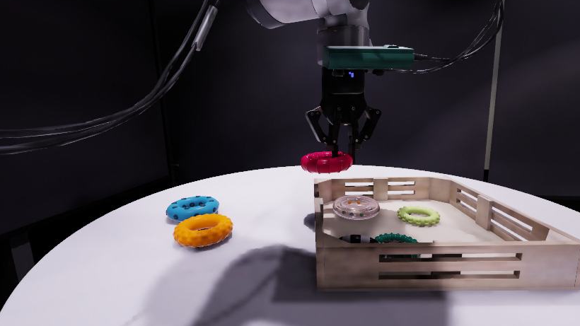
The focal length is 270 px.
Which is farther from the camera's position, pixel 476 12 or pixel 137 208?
pixel 476 12

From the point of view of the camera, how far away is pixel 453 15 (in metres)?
1.34

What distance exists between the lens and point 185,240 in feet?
1.30

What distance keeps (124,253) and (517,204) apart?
692mm

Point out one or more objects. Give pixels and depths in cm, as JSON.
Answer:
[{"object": "red ring", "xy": [339, 165], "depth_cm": 44.6}, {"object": "wooden box", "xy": [464, 234], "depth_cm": 39.2}, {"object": "clear ring", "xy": [367, 207], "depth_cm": 46.0}, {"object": "orange ring", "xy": [207, 237], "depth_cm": 39.8}, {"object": "light green ring", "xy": [428, 212], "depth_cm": 45.8}]

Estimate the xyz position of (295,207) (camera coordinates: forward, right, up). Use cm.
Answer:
(55.1, 1.3, -9.0)

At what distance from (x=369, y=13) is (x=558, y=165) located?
129.5 centimetres

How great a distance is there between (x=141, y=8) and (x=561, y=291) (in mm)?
2031

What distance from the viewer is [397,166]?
1550 mm

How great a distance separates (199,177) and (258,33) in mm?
989

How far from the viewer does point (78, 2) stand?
4.083 feet

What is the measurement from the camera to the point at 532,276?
10.56 inches

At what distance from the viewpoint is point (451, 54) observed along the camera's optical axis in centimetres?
137.9

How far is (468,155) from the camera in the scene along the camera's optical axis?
4.764 feet

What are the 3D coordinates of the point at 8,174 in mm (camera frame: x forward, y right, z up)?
(1010, -994, -39)

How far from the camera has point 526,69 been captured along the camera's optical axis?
1.31 meters

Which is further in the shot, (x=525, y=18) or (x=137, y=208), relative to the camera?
(x=525, y=18)

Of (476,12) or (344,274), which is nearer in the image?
(344,274)
